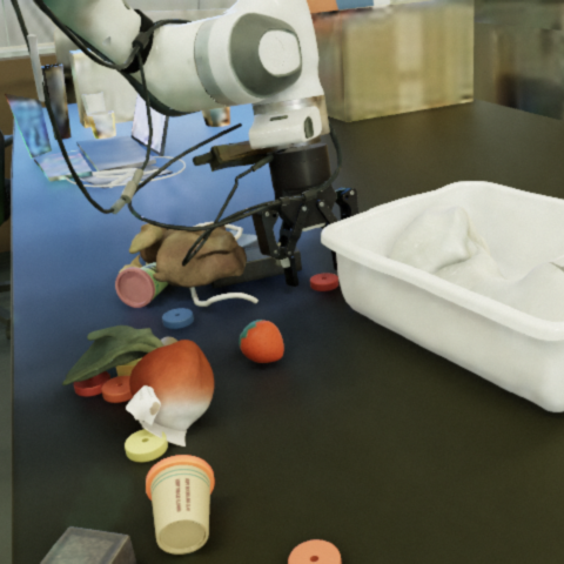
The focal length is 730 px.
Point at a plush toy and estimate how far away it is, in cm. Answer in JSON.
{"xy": [160, 383], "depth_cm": 65.4}
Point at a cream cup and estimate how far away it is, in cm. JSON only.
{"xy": [185, 496], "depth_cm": 53.0}
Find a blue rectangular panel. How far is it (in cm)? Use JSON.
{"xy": [31, 114], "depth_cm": 172.1}
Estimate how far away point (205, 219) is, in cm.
123.6
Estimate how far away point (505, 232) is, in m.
0.934
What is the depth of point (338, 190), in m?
0.927
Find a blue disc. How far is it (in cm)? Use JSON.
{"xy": [183, 316], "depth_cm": 87.2}
